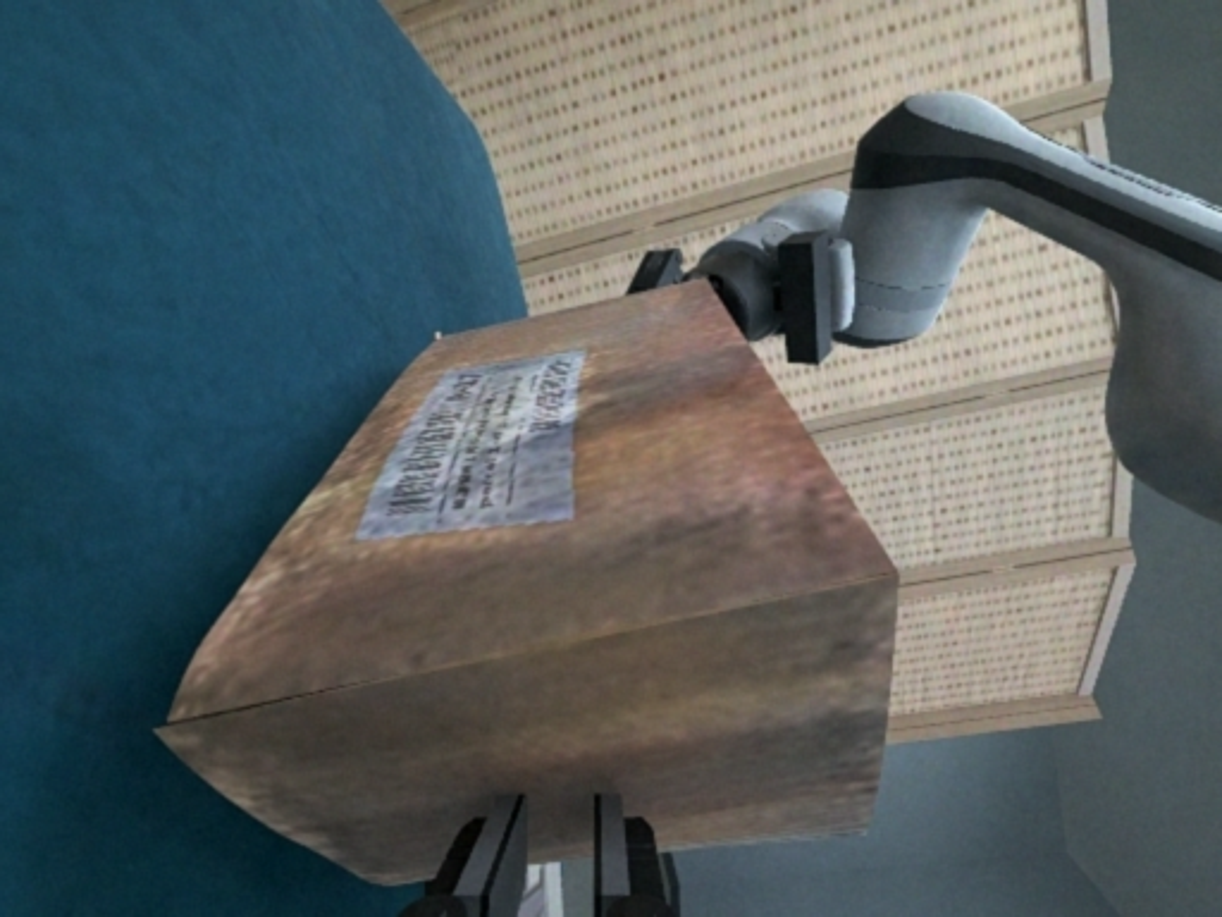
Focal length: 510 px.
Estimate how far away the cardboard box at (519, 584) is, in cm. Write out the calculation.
Physical span ≈ 15.6 cm
Endpoints: (220, 616), (882, 546)
Span in pixels = sqrt((882 - 220)^2 + (616 - 546)^2) = 666 px
Depth = focal length * physical span / span in pixels = 510 * 15.6 / 666 = 11.9 cm
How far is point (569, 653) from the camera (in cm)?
10.2
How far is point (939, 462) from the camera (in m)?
1.056
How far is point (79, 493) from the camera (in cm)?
13.9
